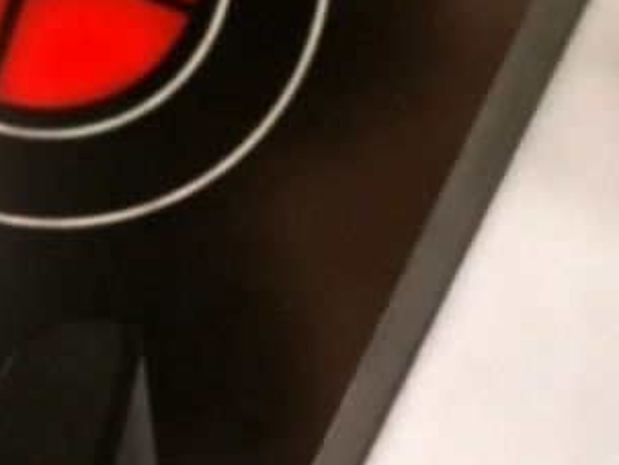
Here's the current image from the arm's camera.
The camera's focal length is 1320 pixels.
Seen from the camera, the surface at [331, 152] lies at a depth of 21.3 cm.
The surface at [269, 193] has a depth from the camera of 21.6 cm.
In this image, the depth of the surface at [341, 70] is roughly 20.9 cm.
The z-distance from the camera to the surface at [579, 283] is 22.4 cm.
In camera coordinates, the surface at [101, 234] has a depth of 21.8 cm.
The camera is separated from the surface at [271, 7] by 20.7 cm.
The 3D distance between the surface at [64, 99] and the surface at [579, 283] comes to 9.1 cm.
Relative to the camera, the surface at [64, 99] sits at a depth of 21.2 cm.
